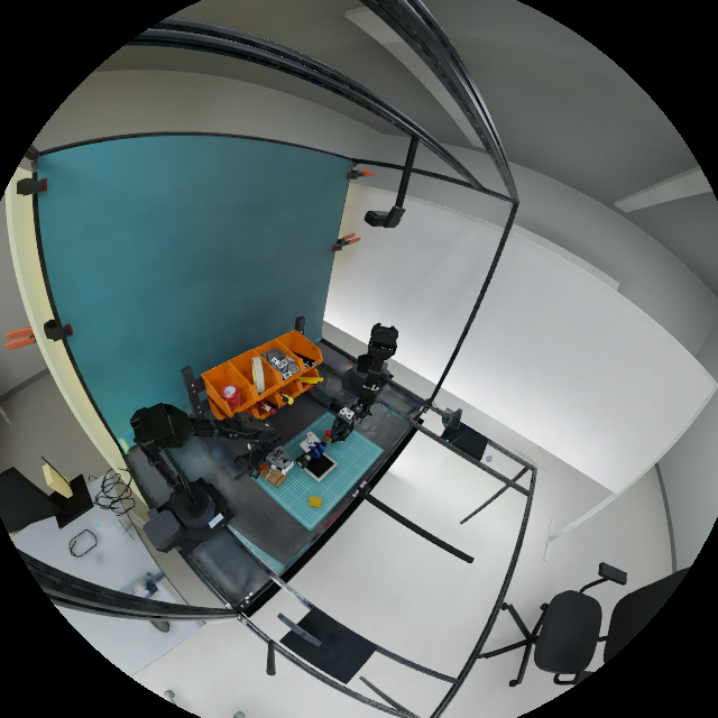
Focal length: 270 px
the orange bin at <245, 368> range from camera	91 cm
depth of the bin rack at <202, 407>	81 cm
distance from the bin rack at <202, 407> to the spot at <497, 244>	136 cm
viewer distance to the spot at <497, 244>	103 cm
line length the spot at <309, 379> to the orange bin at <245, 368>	26 cm
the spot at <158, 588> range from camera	43 cm
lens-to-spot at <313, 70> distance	15 cm
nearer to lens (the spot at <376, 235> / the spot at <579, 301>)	The spot at <579, 301>
